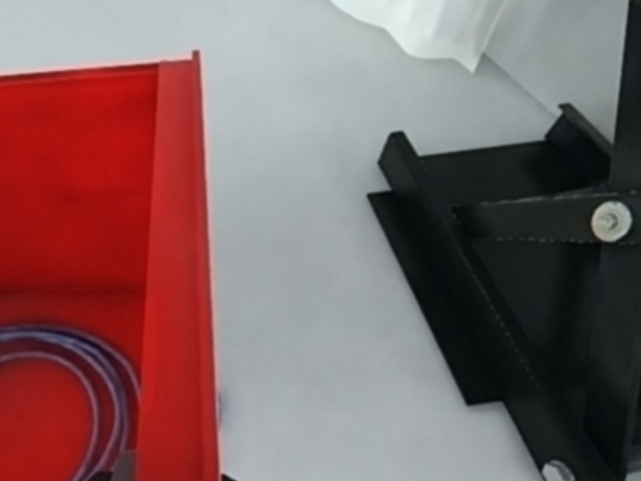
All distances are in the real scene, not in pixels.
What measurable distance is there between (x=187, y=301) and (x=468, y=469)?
1.233 feet

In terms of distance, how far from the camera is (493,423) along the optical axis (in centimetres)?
42.2

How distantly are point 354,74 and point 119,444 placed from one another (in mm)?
664

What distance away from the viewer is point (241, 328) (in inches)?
16.71

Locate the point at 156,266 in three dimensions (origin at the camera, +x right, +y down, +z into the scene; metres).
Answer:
(-0.038, 0.006, 0.094)

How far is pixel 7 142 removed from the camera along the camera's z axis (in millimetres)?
154

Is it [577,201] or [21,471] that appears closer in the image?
[21,471]

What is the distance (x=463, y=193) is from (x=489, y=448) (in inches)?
11.60

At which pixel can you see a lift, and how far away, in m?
(604, 365), 0.392 m

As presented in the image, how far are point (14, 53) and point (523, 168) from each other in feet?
2.505

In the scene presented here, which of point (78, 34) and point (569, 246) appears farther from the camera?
point (78, 34)

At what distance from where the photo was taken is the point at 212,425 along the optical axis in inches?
2.76

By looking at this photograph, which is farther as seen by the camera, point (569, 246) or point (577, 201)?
point (569, 246)

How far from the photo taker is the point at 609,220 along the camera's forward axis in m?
0.369

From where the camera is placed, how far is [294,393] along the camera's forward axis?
39.3cm

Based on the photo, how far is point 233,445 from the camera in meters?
0.348

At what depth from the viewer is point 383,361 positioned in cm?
43.6

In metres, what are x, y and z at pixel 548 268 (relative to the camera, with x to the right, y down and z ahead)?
(0.209, 0.039, 0.544)
